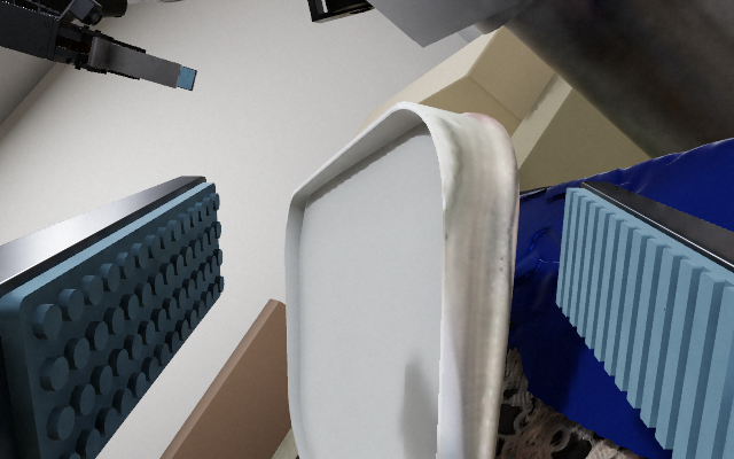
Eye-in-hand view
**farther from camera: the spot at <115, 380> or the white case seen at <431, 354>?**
The white case seen at <431, 354> is the farther one.

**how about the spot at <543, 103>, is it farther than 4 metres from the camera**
No.

